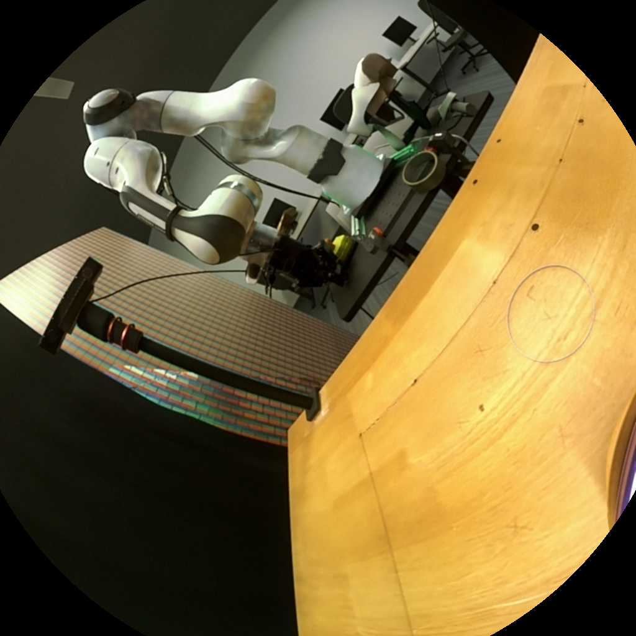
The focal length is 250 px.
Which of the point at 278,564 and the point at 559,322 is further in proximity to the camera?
the point at 278,564

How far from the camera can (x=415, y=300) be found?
11.54 inches

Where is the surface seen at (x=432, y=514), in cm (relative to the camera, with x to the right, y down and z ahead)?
(9.5, 16.3, 14.6)

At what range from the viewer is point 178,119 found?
357 millimetres

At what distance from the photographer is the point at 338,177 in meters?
0.492

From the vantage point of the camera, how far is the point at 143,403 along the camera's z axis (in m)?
0.512

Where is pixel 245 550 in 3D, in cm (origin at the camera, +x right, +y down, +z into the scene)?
(-13.5, 43.3, 30.6)

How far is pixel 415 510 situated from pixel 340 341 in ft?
4.274

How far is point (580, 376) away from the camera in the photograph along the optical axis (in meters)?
0.093

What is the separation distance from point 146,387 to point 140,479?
0.328 meters

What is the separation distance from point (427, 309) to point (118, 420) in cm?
66.1

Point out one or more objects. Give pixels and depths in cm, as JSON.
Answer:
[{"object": "circular ring", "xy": [430, 179], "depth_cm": 35.2}]

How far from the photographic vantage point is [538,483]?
0.289 ft

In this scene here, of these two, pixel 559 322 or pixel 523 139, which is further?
pixel 523 139

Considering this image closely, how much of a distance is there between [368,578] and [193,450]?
1.596 ft

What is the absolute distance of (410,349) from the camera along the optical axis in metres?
0.268

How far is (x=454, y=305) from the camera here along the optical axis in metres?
0.230

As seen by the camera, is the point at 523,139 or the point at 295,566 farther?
the point at 295,566
